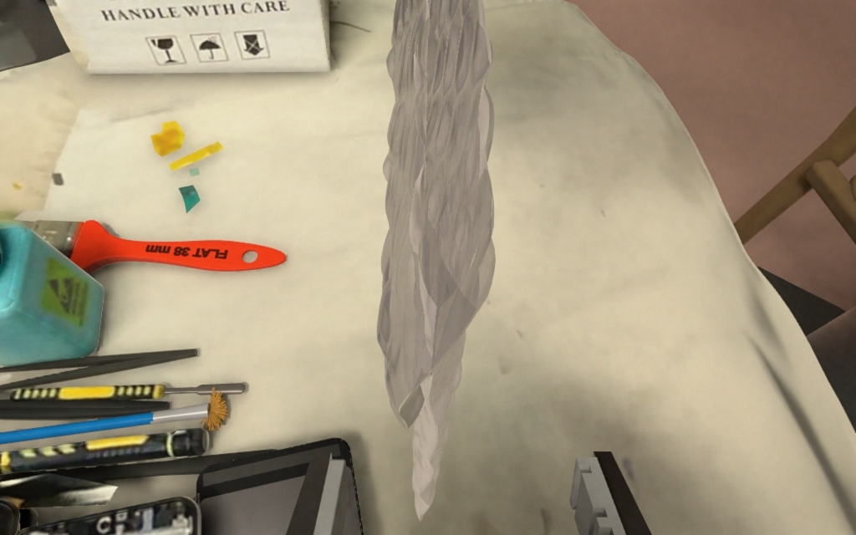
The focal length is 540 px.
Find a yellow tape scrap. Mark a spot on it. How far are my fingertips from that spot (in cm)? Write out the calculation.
Where the fingertips would meet: at (461, 476), depth ≈ 11.0 cm
Yellow tape scrap: at (170, 141), depth ≈ 37.5 cm
Forward = object depth - fingertip depth = 37.5 - 11.0 = 26.5 cm
Right of the fingertips ≈ -18.5 cm
Down from the fingertips ≈ -12.9 cm
Distance = √(forward² + right² + down²) = √(26.5² + (-18.5)² + (-12.9)²) = 34.8 cm
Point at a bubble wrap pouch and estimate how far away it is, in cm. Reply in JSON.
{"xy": [426, 244], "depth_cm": 4.5}
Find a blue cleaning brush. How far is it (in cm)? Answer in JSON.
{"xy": [217, 410], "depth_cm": 28.5}
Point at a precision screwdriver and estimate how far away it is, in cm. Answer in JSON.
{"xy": [43, 461], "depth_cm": 26.5}
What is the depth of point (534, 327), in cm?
32.2
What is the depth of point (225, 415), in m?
0.287
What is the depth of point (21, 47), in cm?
43.2
